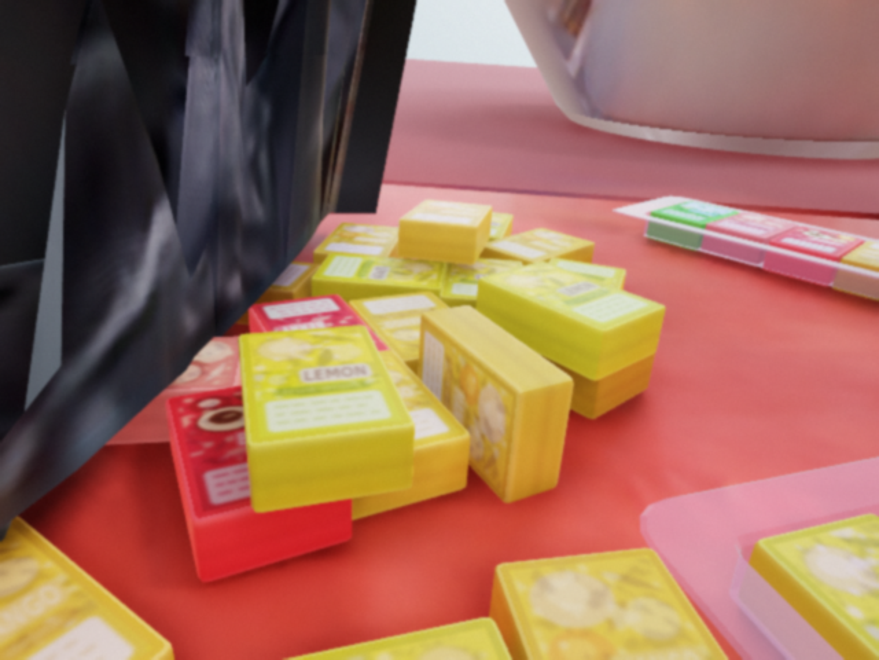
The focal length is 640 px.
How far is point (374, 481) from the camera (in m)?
0.065
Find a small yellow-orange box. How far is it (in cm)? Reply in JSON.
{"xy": [506, 420], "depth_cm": 7.6}
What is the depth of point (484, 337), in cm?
8.5
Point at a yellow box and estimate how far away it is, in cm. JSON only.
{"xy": [364, 429], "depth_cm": 6.3}
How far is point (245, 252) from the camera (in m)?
0.104
